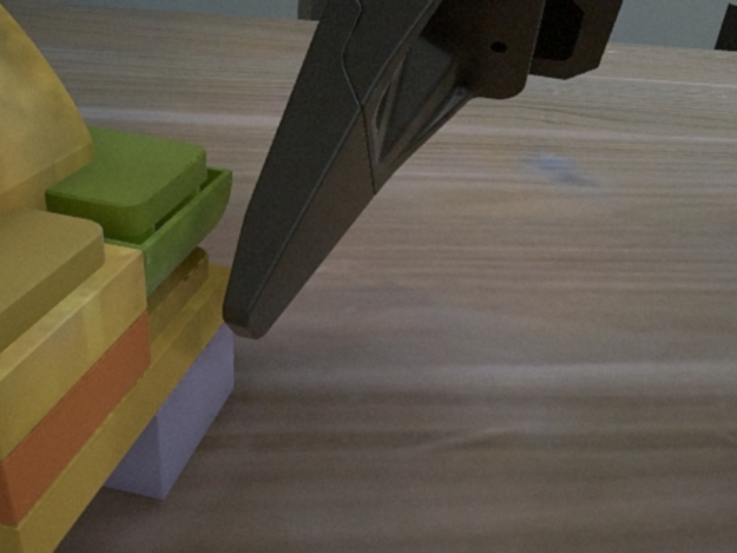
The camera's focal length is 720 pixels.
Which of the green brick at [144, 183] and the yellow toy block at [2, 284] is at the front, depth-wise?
The yellow toy block.

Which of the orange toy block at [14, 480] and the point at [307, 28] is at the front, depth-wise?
The orange toy block at [14, 480].

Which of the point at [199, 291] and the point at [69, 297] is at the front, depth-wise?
The point at [69, 297].

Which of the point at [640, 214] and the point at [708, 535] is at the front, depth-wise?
The point at [708, 535].

